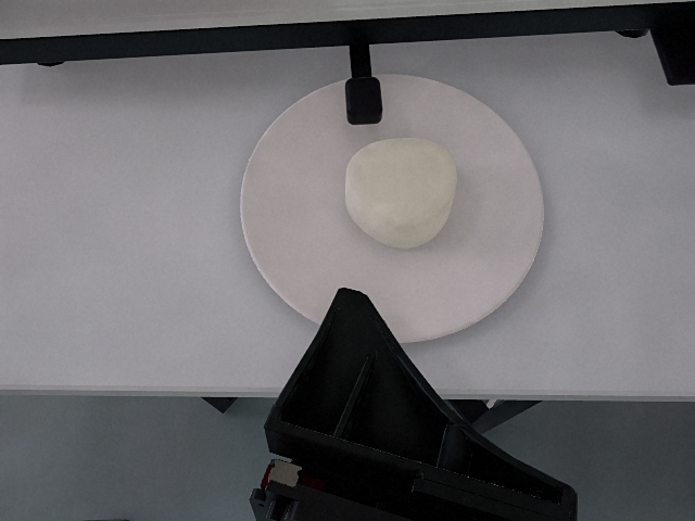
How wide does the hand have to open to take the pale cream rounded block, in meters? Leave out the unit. 0.054
